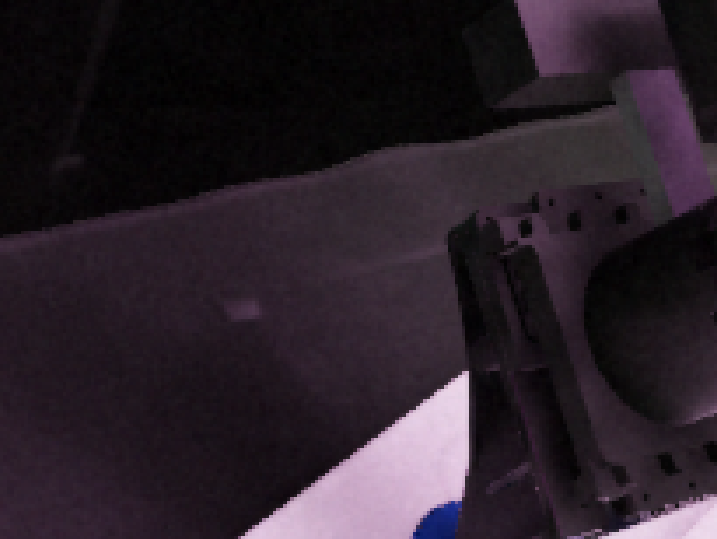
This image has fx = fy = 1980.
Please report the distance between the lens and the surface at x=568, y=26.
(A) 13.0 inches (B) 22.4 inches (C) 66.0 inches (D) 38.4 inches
B

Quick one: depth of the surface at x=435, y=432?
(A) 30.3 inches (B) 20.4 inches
A

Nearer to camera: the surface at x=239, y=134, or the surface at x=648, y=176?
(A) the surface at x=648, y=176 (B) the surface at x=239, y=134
A

